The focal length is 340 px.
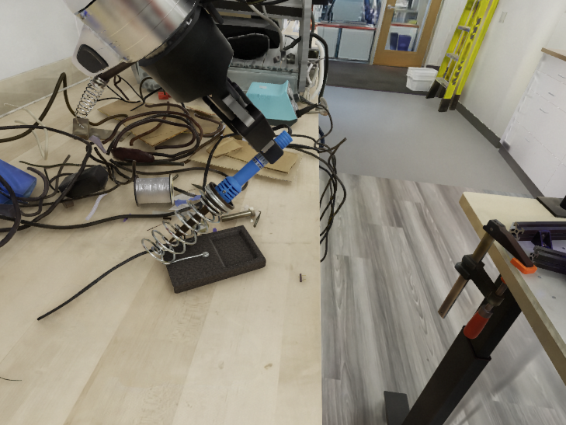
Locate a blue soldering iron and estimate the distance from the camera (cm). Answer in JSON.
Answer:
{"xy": [233, 186], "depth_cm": 40.2}

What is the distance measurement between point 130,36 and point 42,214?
14.67 inches

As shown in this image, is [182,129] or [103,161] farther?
[182,129]

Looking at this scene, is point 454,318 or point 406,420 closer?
point 406,420

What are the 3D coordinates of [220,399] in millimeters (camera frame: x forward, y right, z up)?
(322, -60, -180)

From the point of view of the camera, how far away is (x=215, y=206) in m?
0.398

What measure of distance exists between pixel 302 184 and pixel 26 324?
0.474m

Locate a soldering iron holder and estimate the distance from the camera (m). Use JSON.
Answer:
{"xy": [224, 246], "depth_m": 0.481}

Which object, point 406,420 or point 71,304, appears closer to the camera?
point 71,304

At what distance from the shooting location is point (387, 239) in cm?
205.6

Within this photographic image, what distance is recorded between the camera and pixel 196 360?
0.351 meters

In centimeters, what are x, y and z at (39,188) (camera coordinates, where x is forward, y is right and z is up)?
(57.6, -42.2, 4.2)

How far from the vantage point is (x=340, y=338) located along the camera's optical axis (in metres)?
1.464

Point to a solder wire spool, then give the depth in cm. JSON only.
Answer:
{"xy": [145, 190], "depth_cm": 53.2}

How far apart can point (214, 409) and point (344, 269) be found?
1556 millimetres

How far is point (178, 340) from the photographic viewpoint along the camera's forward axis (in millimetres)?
368

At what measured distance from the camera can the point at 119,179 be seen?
0.620 m

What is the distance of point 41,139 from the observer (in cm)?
72.4

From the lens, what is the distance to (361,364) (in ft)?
4.514

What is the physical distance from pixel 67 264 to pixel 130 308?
123 mm
